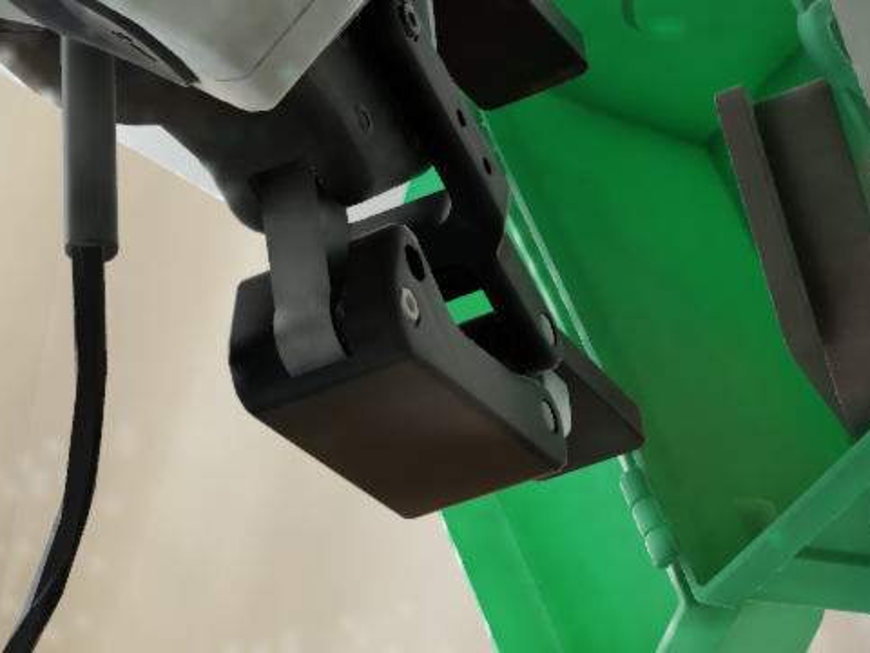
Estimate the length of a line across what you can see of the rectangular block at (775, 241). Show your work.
Real size ≈ 6.1 cm
Opposite edges: (728, 88), (825, 402)
Size in pixels = sqrt((825 - 728)^2 + (402 - 88)^2) = 329 px
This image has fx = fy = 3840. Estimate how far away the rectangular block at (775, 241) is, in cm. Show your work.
Distance from the camera = focal length * real size / size in pixels = 3840 * 6.1 / 329 = 71.2 cm
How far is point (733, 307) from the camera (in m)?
0.765
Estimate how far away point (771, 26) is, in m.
0.782
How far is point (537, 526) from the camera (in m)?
0.799
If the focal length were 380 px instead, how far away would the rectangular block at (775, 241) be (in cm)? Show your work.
Distance from the camera = focal length * real size / size in pixels = 380 * 6.1 / 329 = 7.0 cm
